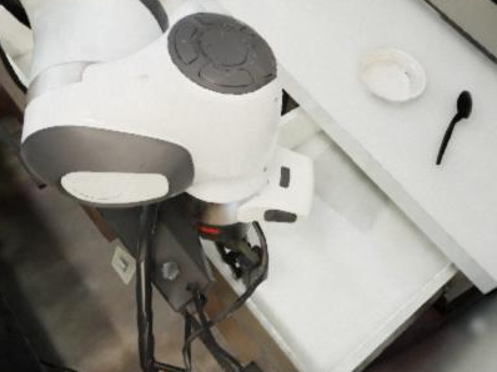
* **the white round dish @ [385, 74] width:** 8.4 cm
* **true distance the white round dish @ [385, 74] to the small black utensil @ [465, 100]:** 11.5 cm
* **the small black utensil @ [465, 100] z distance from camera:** 64.5 cm
